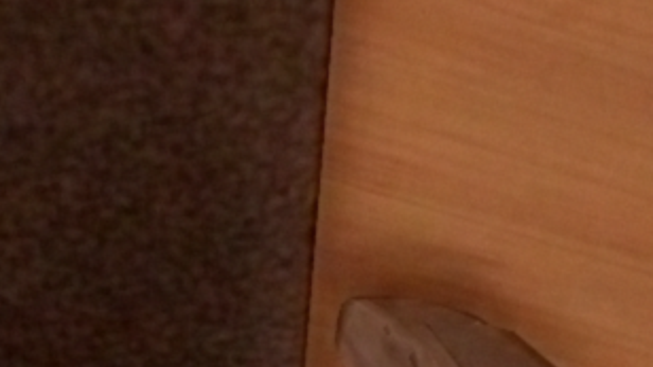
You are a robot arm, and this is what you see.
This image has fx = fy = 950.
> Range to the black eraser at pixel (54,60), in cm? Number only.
9.7
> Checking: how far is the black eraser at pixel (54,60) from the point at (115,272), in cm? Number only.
2.7
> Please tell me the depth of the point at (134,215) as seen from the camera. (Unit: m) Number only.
0.107
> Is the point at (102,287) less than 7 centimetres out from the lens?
No
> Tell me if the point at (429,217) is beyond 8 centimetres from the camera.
Yes
